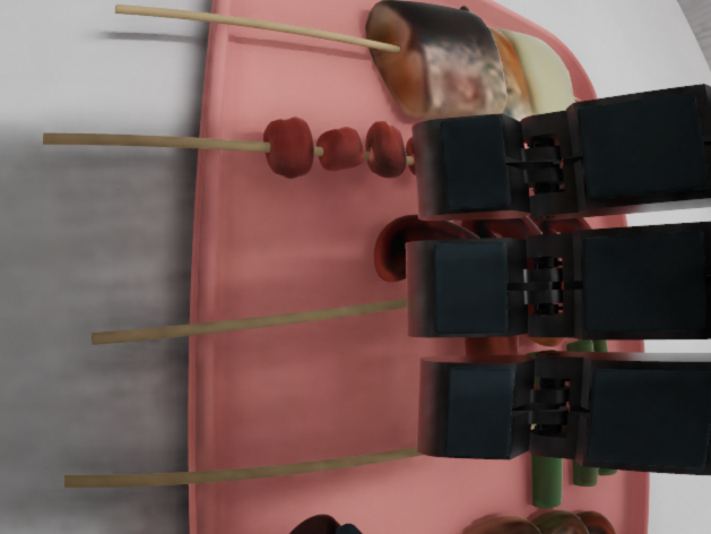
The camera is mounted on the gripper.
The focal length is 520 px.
Would you say the green bean skewer at 259,472 sits under 160 mm away from the camera? Answer yes or no.
Yes
Looking at this photo, what's the depth of the point at 495,378?
120 mm
Can you tell me which is farther away, the red meat skewer at 282,156 or the point at 669,335?
The red meat skewer at 282,156
Check which of the point at 222,396 and the point at 338,207 is farther from the camera.
The point at 338,207
Let me know the depth of the point at 345,263.
165 mm
Depth to the point at 46,24, please.
133 mm
